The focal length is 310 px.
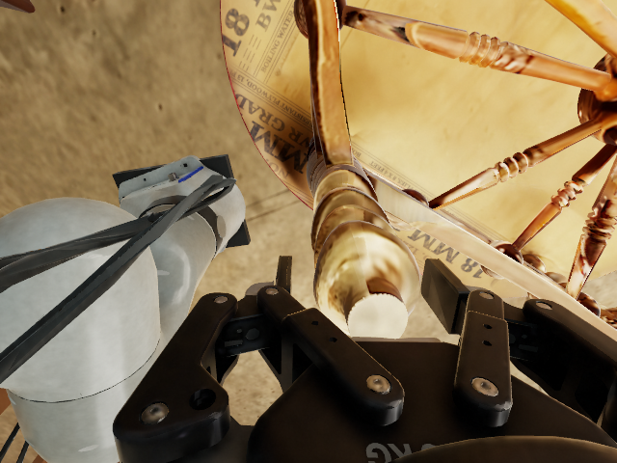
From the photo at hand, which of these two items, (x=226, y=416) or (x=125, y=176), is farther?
(x=125, y=176)

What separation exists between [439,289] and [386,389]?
0.294 feet

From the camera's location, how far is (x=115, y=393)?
0.239m

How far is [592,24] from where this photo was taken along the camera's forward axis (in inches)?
10.18

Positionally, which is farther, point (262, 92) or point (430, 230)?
point (262, 92)

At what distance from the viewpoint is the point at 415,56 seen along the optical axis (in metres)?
0.462

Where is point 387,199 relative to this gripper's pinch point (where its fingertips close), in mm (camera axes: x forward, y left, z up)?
(106, -44, 50)

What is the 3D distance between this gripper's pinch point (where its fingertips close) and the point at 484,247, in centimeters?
19.2

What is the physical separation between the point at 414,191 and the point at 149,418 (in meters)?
0.305

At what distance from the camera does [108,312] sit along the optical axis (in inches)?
8.26

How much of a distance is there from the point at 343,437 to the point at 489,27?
1.863 feet

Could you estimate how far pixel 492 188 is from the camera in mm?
548

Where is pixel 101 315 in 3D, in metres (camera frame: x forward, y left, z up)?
(0.207, 0.138, -0.056)

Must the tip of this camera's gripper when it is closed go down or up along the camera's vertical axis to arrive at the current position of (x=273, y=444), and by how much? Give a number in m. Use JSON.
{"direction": "down", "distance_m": 0.024}

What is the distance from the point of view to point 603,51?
45.9cm

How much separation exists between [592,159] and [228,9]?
1.583 feet

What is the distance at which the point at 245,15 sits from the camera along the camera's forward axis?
0.441 metres

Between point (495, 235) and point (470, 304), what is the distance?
0.556 metres

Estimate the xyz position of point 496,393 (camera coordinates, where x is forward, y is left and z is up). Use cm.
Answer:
(7.1, -4.3, -3.7)

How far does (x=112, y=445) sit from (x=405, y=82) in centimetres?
55.9

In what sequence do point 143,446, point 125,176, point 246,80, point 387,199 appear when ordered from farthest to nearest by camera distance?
point 125,176 → point 246,80 → point 387,199 → point 143,446

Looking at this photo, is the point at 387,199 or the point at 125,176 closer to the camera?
the point at 387,199

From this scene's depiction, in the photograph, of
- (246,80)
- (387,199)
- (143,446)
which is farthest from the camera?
(246,80)

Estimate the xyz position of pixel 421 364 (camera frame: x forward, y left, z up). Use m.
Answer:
(0.089, -0.032, -0.038)

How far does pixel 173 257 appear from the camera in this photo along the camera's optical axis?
349 millimetres

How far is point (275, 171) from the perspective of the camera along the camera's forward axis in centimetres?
53.6

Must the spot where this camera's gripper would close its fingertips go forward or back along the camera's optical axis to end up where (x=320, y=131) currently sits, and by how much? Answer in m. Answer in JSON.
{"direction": "forward", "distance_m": 0.083}
